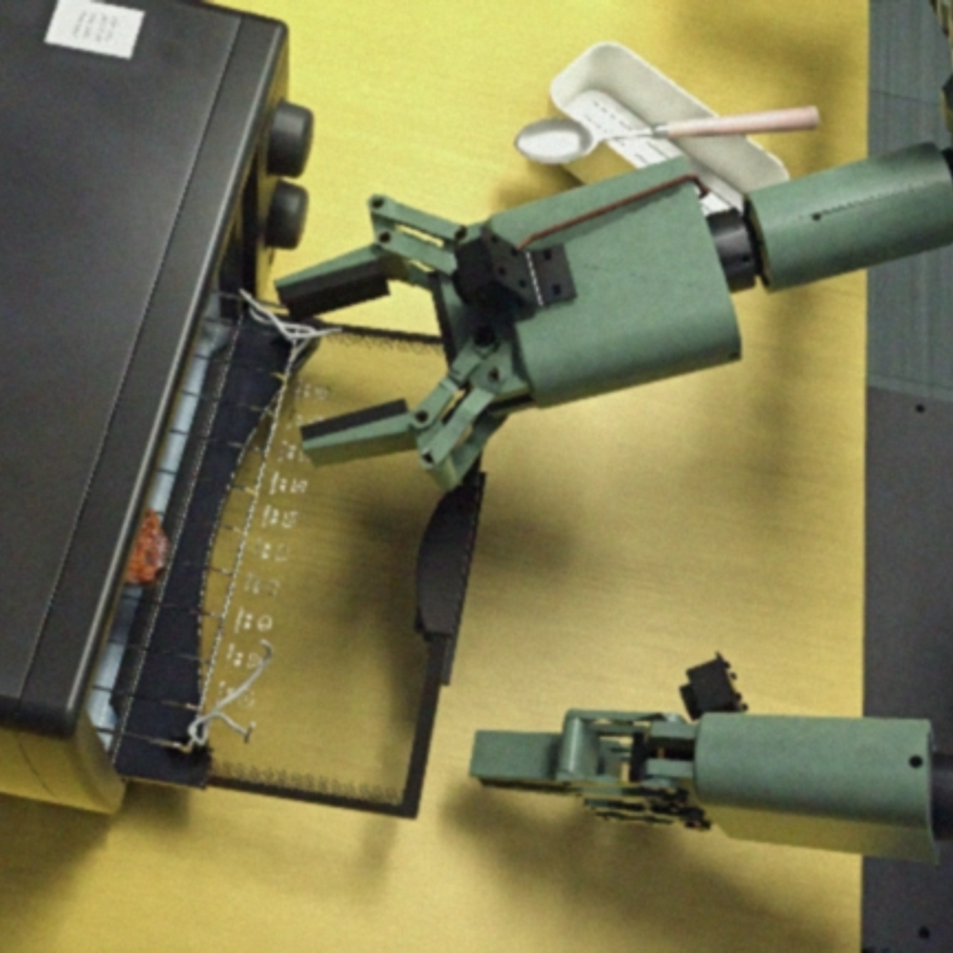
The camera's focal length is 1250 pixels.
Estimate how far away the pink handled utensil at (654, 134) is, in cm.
79.7
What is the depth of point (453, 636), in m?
0.625
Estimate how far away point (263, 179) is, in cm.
61.1
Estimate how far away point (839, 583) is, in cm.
72.0
